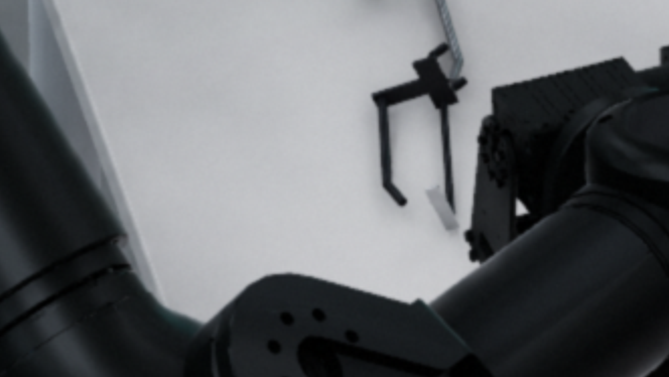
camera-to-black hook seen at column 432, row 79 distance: 2.86 meters
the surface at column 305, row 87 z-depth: 2.89 meters
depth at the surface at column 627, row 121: 2.35 meters
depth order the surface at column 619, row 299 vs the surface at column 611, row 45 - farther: the surface at column 611, row 45
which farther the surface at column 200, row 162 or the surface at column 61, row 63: the surface at column 61, row 63
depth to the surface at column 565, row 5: 2.94 meters
